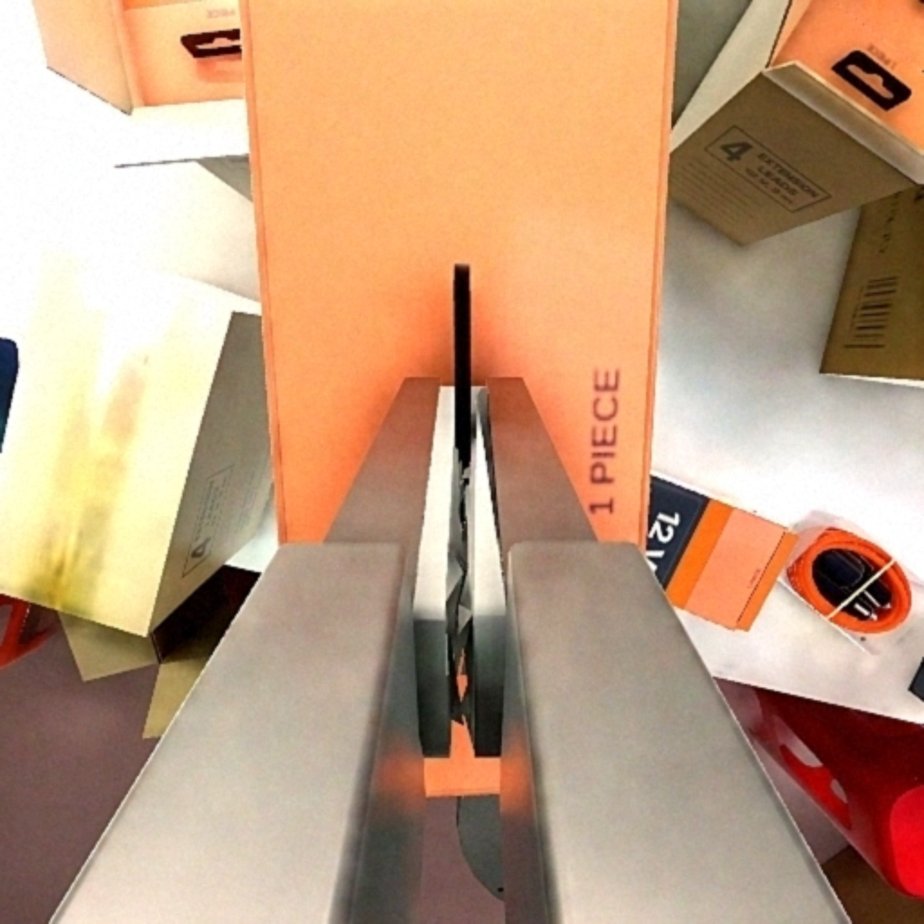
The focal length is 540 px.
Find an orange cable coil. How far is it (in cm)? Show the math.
Pixel: (827, 572)
Edges: (821, 615), (881, 545)
Apparent size = sqrt((881 - 821)**2 + (615 - 545)**2) = 92 px
Real size ~ 8.9 cm
Distance = focal length * real size / apparent size = 540 * 8.9 / 92 = 52.2 cm
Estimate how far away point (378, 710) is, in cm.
2.1
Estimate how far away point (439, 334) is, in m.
0.07
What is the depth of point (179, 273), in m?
0.50
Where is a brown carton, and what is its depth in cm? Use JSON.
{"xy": [798, 139], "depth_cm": 33.2}
